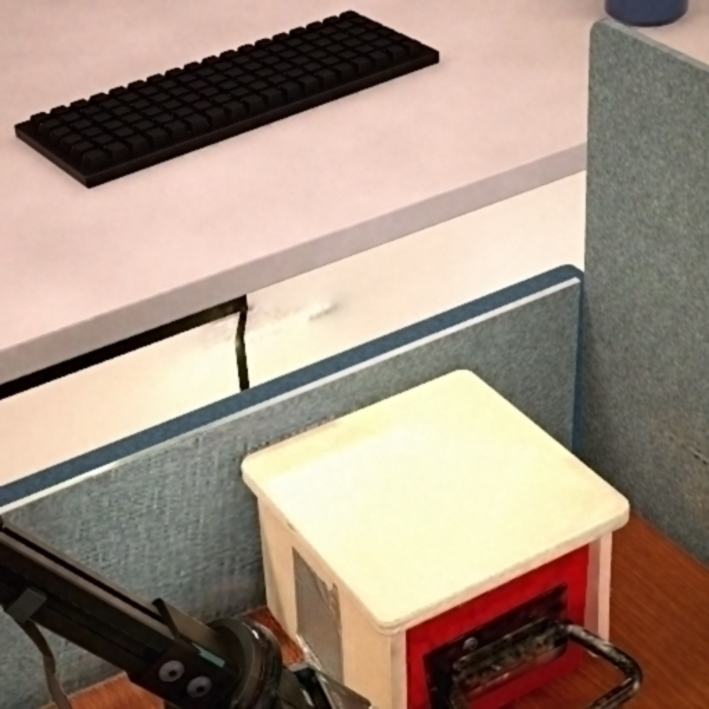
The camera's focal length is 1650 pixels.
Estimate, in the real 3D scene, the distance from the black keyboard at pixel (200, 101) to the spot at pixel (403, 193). 22.3 centimeters.
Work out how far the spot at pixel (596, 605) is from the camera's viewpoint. 88.1 centimeters.
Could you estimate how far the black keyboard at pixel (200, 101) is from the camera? 139.9 centimeters.
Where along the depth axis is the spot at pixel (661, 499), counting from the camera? 100.4 centimeters.
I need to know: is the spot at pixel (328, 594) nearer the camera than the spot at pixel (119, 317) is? Yes.
